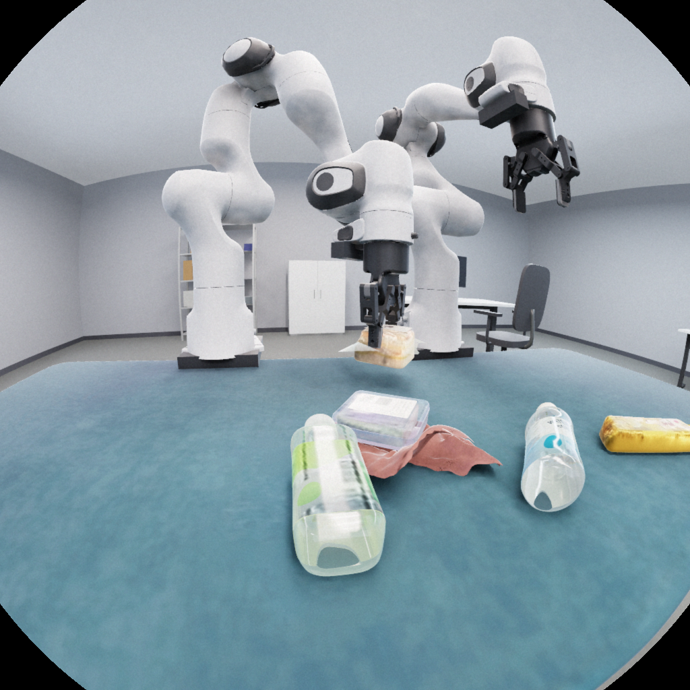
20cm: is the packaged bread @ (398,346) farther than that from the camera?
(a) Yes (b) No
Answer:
a
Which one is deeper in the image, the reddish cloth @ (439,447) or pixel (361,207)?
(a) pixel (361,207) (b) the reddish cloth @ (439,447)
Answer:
a
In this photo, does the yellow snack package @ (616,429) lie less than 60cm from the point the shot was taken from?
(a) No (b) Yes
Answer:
b
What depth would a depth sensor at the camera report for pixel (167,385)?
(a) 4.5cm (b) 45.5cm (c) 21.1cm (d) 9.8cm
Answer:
b
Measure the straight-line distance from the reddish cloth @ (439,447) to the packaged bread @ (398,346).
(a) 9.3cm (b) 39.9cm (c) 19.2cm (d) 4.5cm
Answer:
c
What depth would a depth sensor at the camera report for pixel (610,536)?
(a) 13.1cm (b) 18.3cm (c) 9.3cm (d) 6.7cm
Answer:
a
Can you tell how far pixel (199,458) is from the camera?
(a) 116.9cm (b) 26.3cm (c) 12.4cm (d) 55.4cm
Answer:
b
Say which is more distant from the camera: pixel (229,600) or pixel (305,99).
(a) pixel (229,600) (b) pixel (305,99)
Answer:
b
